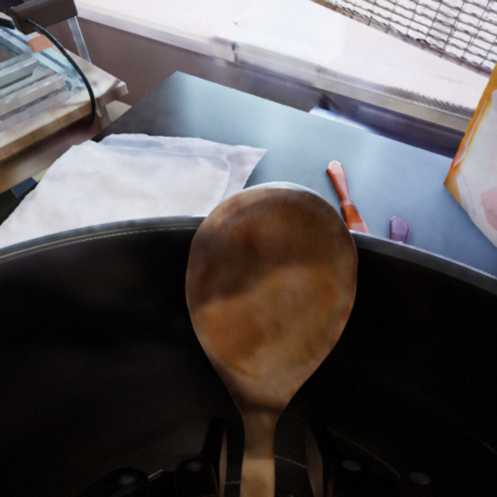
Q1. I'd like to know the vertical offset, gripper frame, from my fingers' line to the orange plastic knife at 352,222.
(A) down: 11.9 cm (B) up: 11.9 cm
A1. B

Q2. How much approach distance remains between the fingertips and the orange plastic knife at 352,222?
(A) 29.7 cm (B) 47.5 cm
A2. A

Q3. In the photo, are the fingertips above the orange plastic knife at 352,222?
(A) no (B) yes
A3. A

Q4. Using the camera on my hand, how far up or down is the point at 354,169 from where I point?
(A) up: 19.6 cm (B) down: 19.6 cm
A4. A

